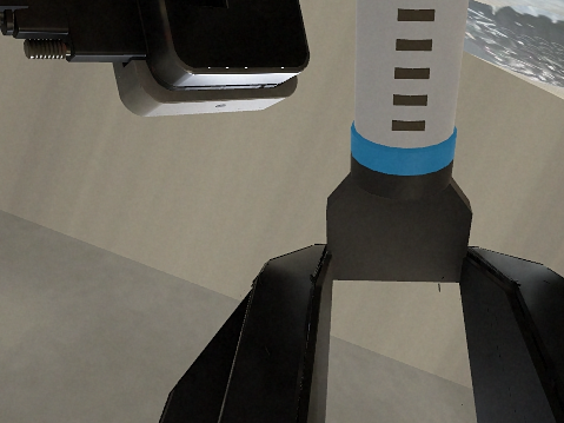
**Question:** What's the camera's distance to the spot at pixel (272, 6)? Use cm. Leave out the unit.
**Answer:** 16.5

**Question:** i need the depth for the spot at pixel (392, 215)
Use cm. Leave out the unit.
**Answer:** 9.4

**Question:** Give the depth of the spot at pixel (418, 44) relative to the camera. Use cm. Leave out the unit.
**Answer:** 7.4

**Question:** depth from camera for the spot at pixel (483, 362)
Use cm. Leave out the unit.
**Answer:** 8.2

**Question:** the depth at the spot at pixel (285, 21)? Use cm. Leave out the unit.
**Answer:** 16.6

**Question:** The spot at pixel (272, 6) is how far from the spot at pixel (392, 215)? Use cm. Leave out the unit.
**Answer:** 9.1

